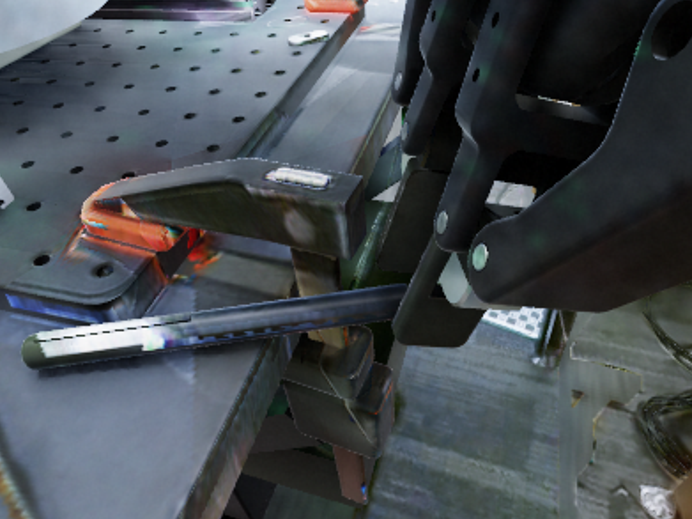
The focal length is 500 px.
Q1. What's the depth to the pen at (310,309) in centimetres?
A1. 14.5 cm.

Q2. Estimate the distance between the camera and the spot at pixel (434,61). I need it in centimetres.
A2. 11.5 cm.

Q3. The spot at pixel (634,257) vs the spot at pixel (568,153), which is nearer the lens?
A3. The spot at pixel (634,257).

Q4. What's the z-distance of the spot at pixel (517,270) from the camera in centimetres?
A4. 7.8 cm.

